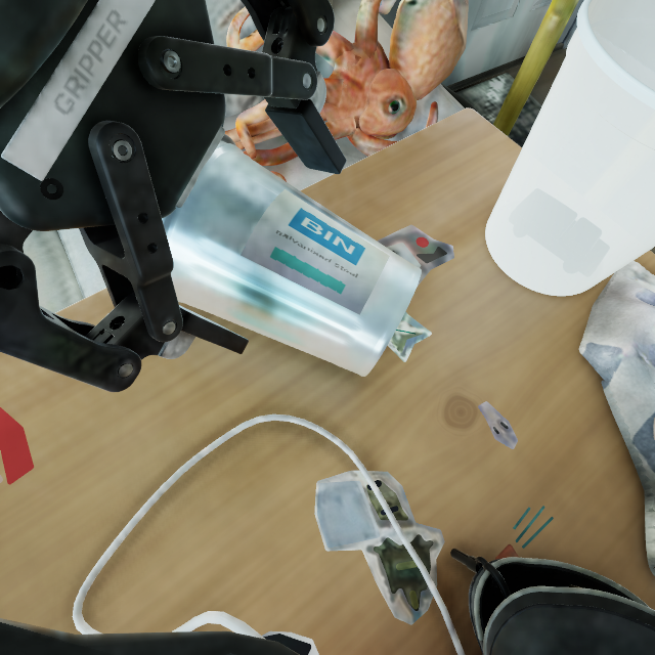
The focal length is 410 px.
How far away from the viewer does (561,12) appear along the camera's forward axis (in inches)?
42.21

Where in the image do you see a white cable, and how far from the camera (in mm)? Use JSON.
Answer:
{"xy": [172, 479], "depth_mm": 187}

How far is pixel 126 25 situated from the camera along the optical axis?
3.90 inches

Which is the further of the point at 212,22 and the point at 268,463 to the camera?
the point at 212,22

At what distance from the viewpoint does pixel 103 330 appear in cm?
13.8

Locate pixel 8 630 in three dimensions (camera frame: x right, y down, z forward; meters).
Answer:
(-0.033, 0.031, 0.042)

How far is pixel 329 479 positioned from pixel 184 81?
18.1 cm

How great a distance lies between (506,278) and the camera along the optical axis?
0.277 metres

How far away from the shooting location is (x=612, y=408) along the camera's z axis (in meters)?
0.239

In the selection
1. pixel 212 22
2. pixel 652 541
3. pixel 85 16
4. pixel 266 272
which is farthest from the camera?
pixel 212 22

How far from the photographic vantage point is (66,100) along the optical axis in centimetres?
9.5

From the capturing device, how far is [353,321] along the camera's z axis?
188 millimetres

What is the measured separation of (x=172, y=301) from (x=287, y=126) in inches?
3.49

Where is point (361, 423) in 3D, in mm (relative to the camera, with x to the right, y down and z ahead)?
(19, 53, 226)

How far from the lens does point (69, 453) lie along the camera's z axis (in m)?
0.208

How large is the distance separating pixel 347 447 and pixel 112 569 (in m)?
0.122

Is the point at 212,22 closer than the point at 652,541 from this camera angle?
No

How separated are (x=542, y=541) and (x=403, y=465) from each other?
0.254ft
